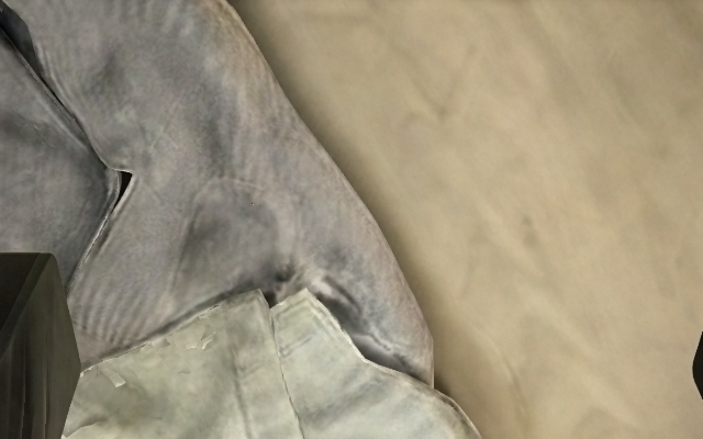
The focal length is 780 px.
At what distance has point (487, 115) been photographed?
0.813 feet

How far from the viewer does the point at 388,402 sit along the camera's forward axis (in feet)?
0.77

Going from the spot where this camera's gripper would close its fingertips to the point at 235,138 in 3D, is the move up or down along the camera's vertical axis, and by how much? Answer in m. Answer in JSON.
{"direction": "up", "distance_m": 0.029}

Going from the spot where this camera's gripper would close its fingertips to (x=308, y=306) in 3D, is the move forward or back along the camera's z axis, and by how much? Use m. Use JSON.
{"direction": "forward", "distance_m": 0.110}

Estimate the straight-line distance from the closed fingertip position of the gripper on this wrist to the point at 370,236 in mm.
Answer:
124

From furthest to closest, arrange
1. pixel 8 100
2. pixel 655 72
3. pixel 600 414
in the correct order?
pixel 600 414 → pixel 655 72 → pixel 8 100

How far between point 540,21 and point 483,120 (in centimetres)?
3.5

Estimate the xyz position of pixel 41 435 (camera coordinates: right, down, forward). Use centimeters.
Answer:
(-3.6, 2.5, 9.1)

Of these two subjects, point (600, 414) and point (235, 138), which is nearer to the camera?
point (235, 138)

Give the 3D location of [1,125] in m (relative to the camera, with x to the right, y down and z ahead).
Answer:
(-0.103, -0.028, 0.229)

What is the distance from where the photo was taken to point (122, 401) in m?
0.24

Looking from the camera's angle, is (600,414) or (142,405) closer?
(142,405)

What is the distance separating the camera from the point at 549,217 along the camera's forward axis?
25.5cm

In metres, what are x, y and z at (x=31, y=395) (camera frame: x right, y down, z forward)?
(-0.037, 0.020, 0.089)

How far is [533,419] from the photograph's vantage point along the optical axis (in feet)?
0.88

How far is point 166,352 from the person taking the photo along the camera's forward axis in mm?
238

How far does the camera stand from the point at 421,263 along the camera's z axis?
0.844ft

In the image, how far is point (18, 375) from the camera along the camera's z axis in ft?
0.28

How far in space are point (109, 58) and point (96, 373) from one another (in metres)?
0.10

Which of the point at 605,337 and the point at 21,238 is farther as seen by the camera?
the point at 605,337

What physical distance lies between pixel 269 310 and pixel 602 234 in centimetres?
11.2

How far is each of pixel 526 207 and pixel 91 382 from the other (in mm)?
148

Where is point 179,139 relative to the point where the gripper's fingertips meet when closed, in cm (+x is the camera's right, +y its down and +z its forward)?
(-5.3, -2.8, 10.0)

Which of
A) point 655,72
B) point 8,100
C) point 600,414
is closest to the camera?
point 8,100

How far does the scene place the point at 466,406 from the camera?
268 millimetres

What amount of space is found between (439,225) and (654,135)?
0.07 m

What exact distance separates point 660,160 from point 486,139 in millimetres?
57
